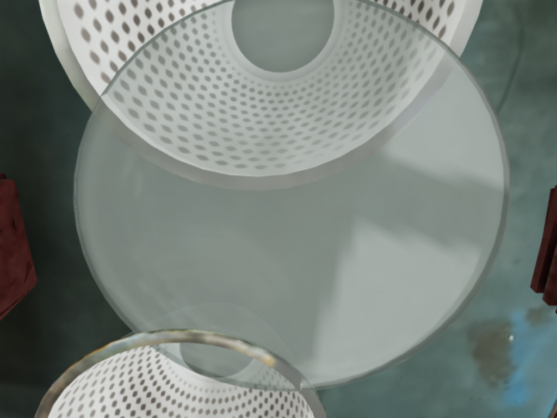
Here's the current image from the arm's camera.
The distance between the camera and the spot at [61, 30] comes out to 7 cm.
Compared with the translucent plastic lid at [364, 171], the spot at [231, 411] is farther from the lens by 7 cm.
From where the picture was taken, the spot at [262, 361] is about 10 cm away.
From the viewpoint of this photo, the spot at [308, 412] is 12 cm away.
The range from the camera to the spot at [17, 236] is 8 cm.
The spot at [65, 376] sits 10 cm from the camera.
